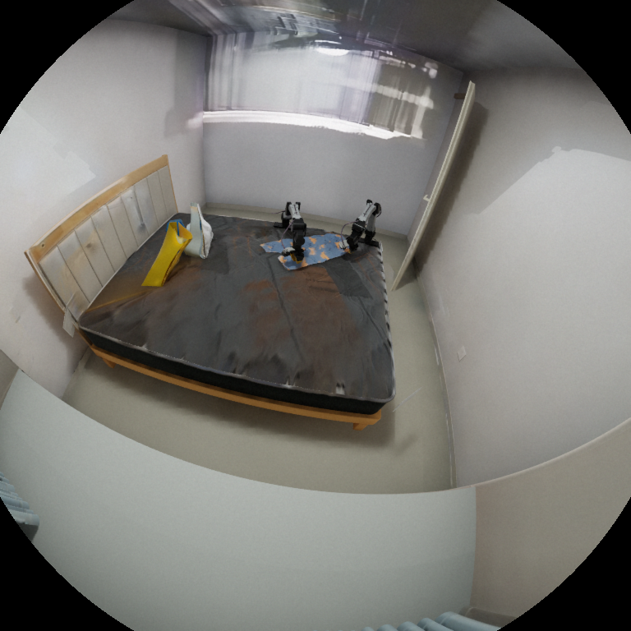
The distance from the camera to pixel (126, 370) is 1.48 m.
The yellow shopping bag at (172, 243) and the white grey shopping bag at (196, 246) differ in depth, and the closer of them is the yellow shopping bag.
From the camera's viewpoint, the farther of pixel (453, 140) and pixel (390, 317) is pixel (390, 317).
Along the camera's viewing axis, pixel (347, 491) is 1.24 m out.
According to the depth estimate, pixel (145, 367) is 1.25 m from the camera.
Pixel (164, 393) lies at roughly 1.45 m from the camera.
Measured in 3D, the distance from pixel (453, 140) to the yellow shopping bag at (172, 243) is 2.08 m.
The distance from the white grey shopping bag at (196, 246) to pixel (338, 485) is 1.80 m.
